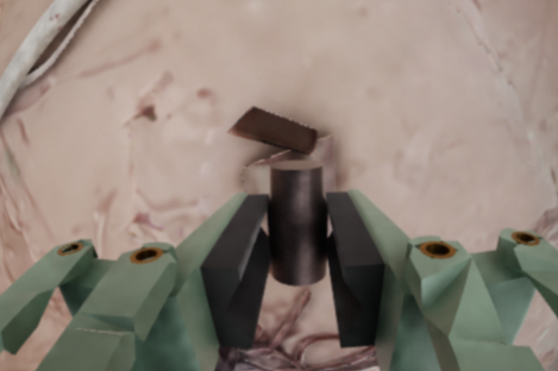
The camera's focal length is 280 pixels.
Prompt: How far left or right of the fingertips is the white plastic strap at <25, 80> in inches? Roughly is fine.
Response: left: 10

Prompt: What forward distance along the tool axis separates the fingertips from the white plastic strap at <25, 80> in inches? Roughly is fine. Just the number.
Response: 4

